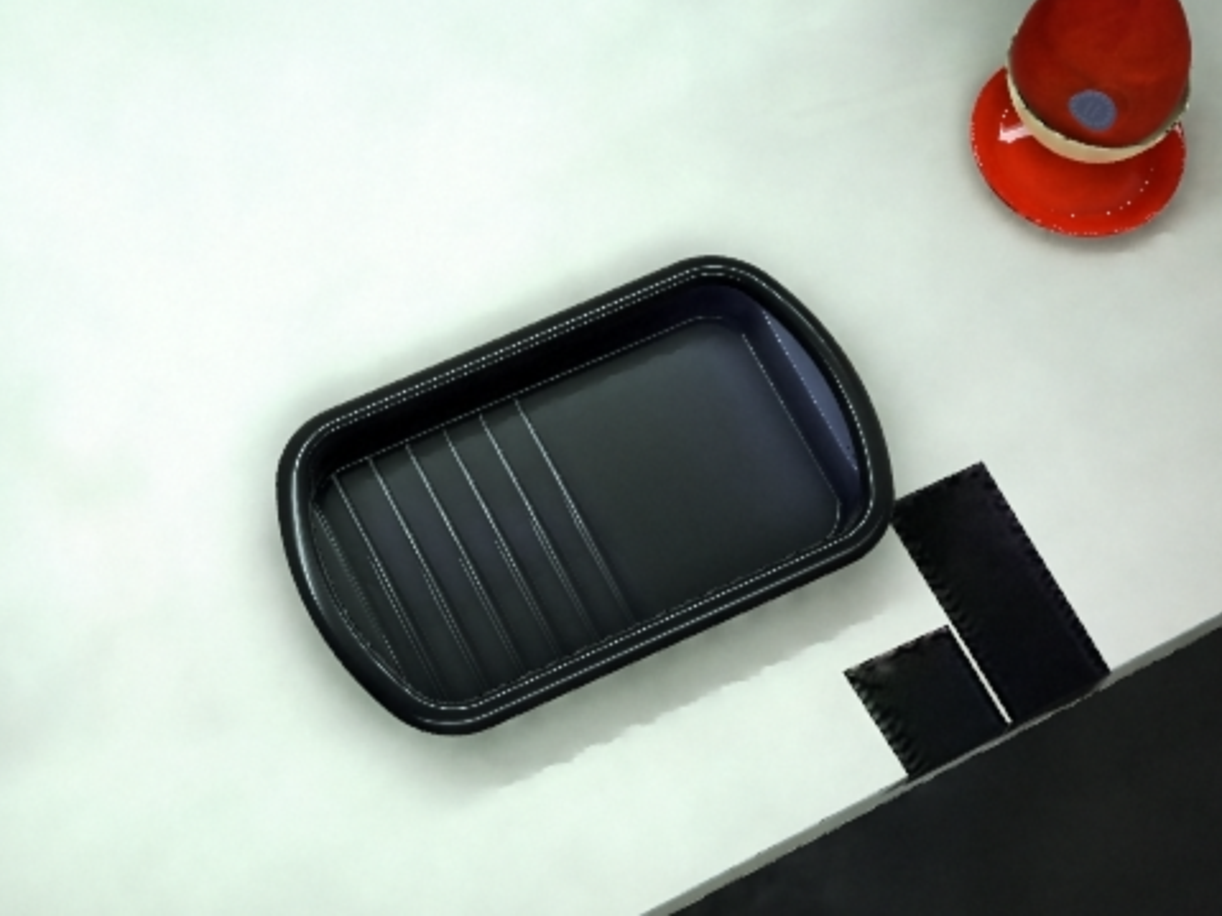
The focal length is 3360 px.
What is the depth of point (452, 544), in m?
1.407
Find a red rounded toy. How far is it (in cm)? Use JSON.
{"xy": [1098, 31], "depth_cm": 143.7}
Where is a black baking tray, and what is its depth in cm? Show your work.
Location: (623, 524)
Endpoints: (307, 612), (859, 375)
Size in the image = √((859 - 307)² + (612 - 375)²) = 601 px
Actual size ≈ 25.5 cm
Distance from the camera = focal length × actual size / size in the image = 3360 × 25.5 / 601 = 142.6 cm
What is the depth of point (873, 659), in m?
1.397
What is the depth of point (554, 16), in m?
1.527
